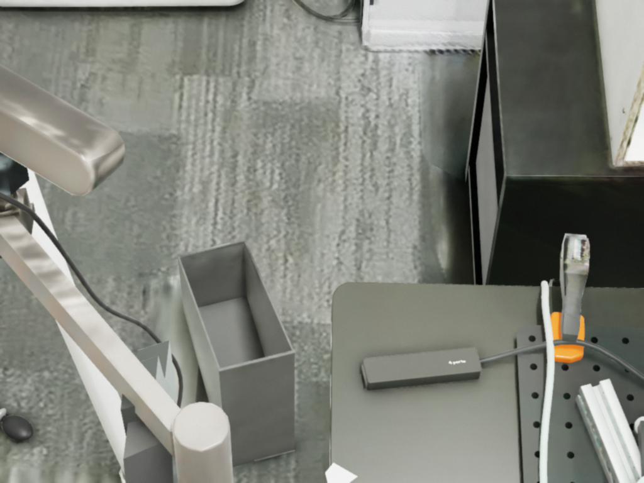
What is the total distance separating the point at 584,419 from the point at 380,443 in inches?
6.38

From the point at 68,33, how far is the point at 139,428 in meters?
1.745

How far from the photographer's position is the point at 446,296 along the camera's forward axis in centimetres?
143.6

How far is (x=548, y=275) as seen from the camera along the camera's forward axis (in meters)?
2.183

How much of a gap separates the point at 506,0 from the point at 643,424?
88.8cm

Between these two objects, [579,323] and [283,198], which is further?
[283,198]

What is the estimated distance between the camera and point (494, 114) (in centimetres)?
215.7

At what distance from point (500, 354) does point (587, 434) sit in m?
0.095

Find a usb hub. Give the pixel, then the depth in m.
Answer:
(427, 366), 1.386 m

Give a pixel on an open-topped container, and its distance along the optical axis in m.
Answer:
(213, 295), 2.414 m

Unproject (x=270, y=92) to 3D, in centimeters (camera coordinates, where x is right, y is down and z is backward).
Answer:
(-7.9, -22.7, -262.2)

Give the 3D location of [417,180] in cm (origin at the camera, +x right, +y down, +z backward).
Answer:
(14.1, -9.0, -254.6)

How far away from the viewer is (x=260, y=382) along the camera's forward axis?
211.2 centimetres

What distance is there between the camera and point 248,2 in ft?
8.879

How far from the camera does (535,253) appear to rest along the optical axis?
2.133 meters

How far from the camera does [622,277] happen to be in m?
2.185

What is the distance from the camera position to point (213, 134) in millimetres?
2582

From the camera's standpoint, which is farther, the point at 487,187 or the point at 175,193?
the point at 175,193

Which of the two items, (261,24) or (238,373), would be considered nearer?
(238,373)
